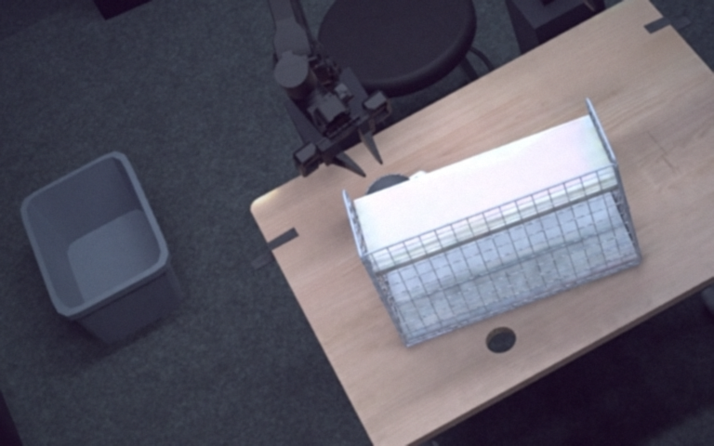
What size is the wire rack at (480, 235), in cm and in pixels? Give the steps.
Physical span ≈ 40.1 cm
Edges: (368, 273), (620, 178)
Apparent span = sqrt((620 - 368)^2 + (273 - 178)^2) = 269 px
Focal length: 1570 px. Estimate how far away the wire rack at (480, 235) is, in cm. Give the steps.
Depth = focal length * physical span / apparent span = 1570 * 40.1 / 269 = 234.0 cm
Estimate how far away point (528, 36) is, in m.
2.924
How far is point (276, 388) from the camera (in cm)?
335.2
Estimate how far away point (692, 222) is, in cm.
249.1
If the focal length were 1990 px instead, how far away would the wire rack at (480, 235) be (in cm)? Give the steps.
Depth = focal length * physical span / apparent span = 1990 * 40.1 / 269 = 296.7 cm
